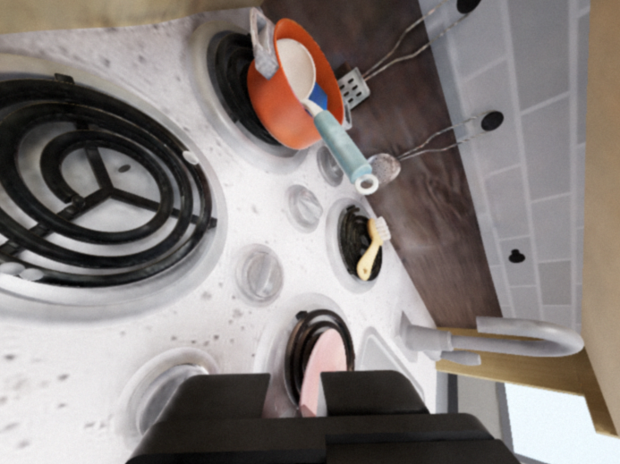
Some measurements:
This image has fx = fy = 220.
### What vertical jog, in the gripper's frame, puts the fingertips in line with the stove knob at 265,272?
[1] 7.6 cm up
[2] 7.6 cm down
1

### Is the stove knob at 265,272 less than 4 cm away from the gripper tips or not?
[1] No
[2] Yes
1

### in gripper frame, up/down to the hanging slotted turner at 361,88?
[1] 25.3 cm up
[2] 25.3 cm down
1

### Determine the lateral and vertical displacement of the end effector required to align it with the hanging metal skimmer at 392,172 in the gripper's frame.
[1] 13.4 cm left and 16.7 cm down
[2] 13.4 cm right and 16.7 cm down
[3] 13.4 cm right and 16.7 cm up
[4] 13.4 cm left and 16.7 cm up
3

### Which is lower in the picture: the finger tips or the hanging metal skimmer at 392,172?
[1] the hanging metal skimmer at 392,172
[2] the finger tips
2

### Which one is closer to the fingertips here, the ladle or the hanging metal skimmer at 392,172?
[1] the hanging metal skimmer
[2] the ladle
2

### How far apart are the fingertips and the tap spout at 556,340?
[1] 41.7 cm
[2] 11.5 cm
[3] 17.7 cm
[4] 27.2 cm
4

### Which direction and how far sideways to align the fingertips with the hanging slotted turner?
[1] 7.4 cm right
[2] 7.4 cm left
1

